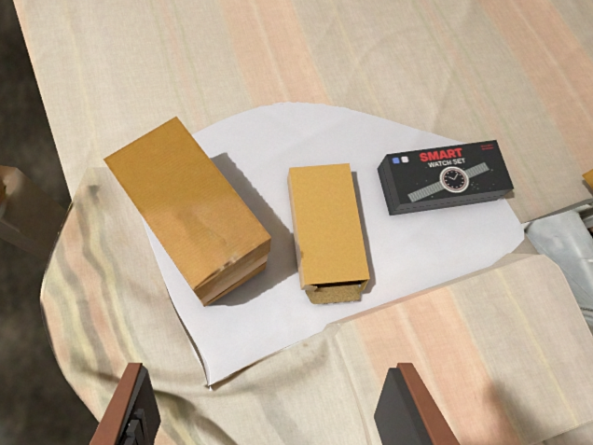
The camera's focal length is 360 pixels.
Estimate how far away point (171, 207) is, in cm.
45.4
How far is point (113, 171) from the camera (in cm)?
46.6
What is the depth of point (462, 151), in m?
0.598
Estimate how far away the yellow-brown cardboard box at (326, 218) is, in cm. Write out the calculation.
Real size: about 22.6 cm
Endpoints: (320, 165), (337, 302)
Size in pixels = sqrt((337 - 320)^2 + (302 - 165)^2) = 138 px
Distance = focal length * real size / size in pixels = 360 * 22.6 / 138 = 59.0 cm
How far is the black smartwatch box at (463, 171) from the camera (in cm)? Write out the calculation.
Real size: about 19.6 cm
Endpoints: (387, 182), (506, 166)
Size in pixels = sqrt((506 - 387)^2 + (182 - 166)^2) = 120 px
Distance = focal length * real size / size in pixels = 360 * 19.6 / 120 = 58.8 cm
